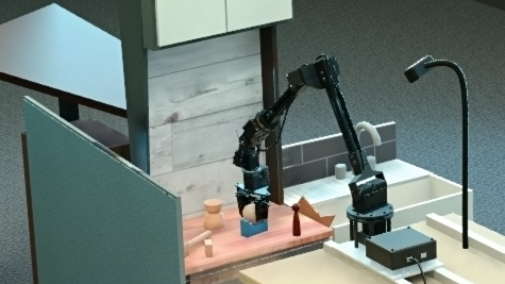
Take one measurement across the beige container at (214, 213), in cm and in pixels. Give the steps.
Physical size ≈ 6.4 cm
Opposite edges: (214, 199), (214, 229)
Size in the image = 229 - 199 = 30 px
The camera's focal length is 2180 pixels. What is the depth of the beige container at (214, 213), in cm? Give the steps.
Depth = focal length · physical size / size in the image = 2180 · 6.4 / 30 = 465.1 cm
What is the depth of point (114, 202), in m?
4.430
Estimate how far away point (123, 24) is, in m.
4.368
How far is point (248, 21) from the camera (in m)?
4.420
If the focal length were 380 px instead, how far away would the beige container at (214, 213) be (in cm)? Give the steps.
Depth = focal length · physical size / size in the image = 380 · 6.4 / 30 = 81.1 cm
